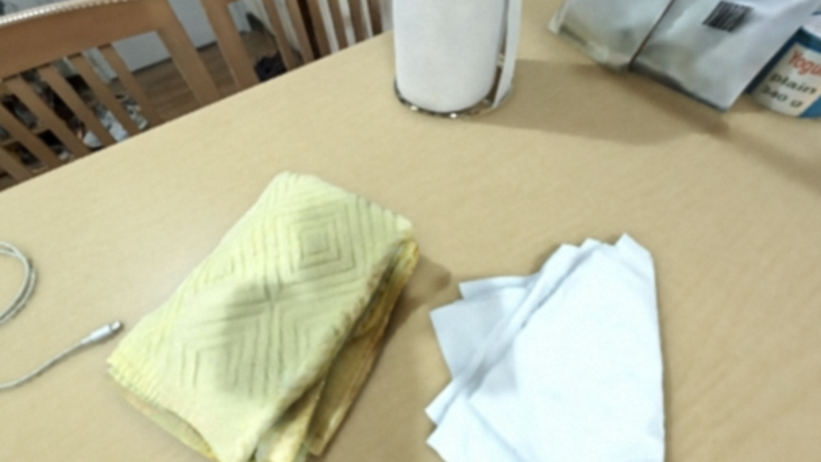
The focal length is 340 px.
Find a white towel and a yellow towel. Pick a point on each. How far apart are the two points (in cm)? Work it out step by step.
White towel: at (540, 389), depth ≈ 23.6 cm
Yellow towel: at (326, 300), depth ≈ 26.7 cm
Offset in the image plane ≈ 16.2 cm
Depth offset = 26.7 - 23.6 = 3.1 cm
Distance = sqrt(offset in the image plane^2 + depth offset^2) = sqrt(16.2^2 + 3.1^2) = 16.5 cm
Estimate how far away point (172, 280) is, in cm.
33.1
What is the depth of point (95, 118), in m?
0.604
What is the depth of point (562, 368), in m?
0.242
